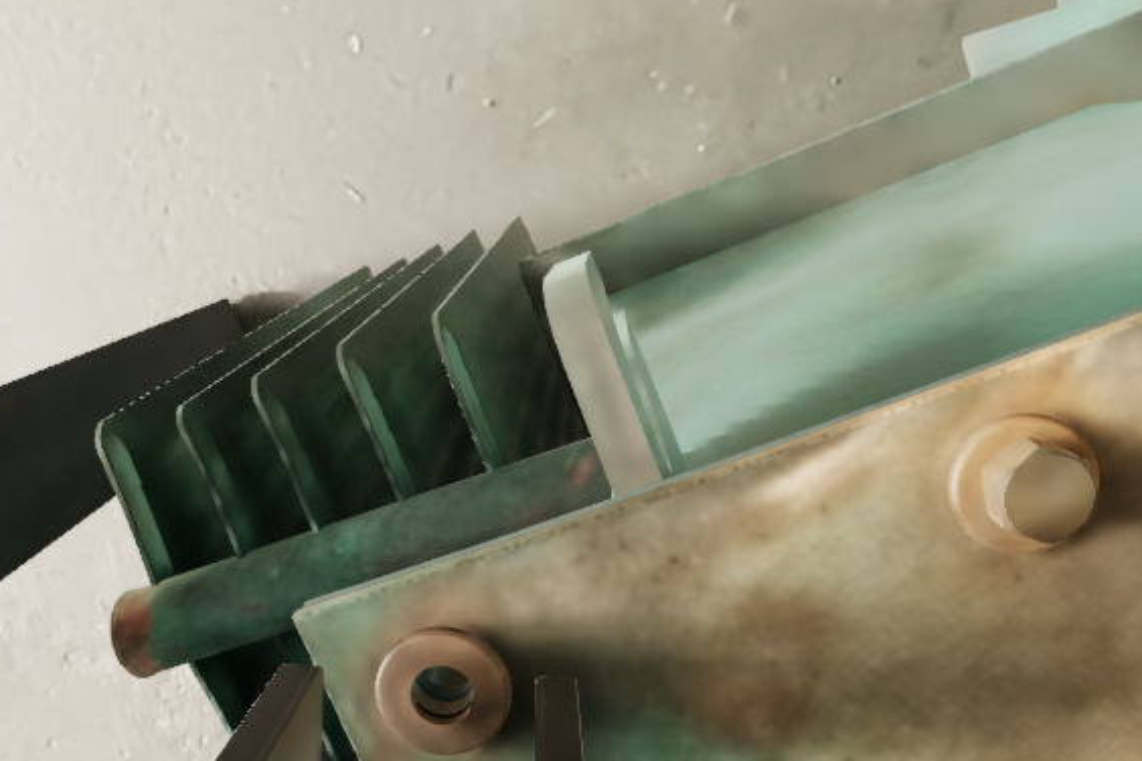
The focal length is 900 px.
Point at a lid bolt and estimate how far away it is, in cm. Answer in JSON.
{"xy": [1043, 482], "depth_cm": 14.0}
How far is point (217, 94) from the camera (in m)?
1.178
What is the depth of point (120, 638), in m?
0.479
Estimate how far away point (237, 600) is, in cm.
47.2
